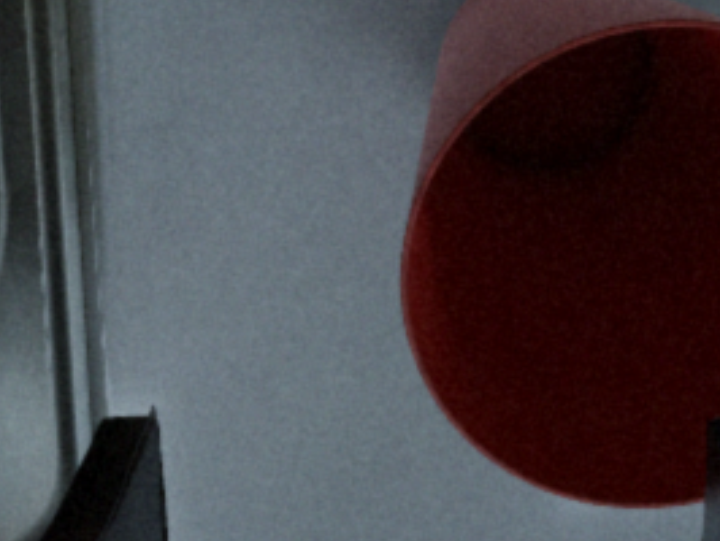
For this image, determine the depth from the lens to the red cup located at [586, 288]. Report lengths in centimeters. About 33 centimeters from the camera.
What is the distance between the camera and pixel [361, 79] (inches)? Looks like 15 inches.
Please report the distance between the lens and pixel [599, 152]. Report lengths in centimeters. The camera is 39 centimeters from pixel [599, 152].
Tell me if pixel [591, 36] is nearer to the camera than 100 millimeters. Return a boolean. False
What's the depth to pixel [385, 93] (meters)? Around 0.39 meters.
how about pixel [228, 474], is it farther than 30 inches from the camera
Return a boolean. False
